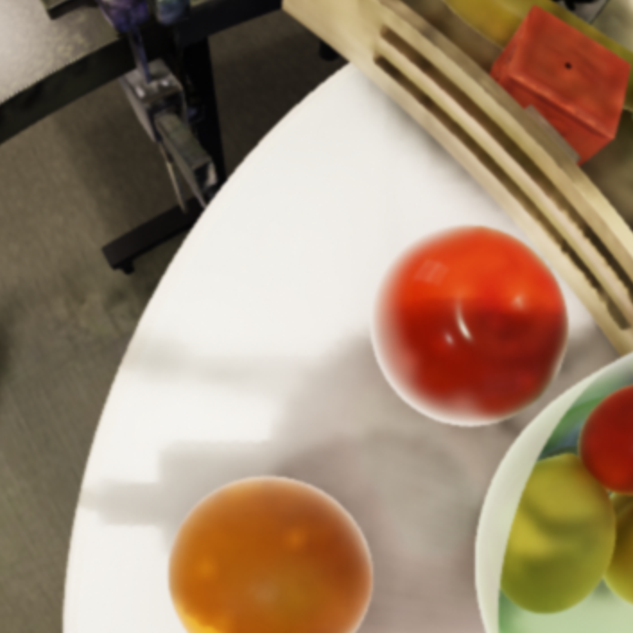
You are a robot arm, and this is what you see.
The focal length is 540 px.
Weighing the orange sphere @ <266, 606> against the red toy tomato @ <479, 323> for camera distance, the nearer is the orange sphere.
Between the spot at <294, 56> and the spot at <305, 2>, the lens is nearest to the spot at <305, 2>.
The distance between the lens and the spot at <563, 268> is 24cm.
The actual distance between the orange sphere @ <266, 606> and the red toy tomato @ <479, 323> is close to 11cm.
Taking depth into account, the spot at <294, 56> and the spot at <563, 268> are 146cm apart.
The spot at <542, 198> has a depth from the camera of 22cm.
